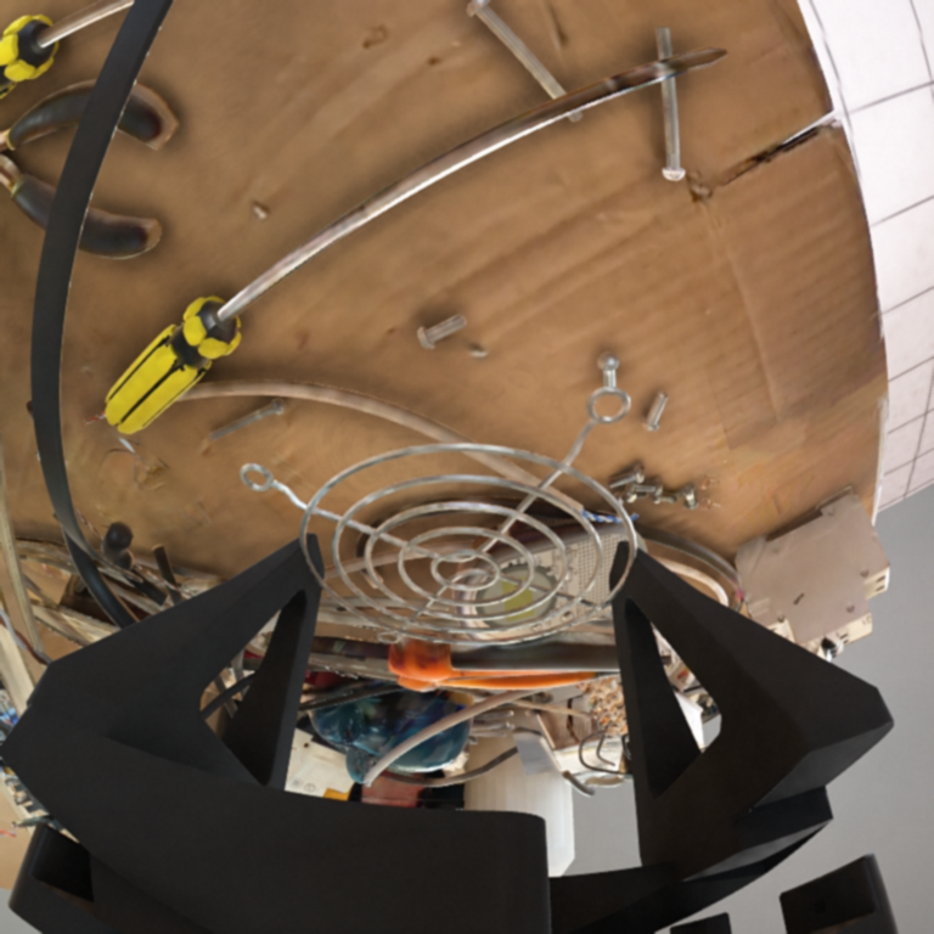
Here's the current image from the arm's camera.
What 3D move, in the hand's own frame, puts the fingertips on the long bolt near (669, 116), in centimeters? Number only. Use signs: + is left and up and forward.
[-4.7, 10.9, 2.6]
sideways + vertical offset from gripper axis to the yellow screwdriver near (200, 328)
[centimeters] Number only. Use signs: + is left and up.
[7.5, 5.5]
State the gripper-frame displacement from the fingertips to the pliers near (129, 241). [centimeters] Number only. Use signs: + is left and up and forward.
[9.6, 8.4, 2.6]
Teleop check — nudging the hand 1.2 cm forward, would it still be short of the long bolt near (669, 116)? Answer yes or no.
yes
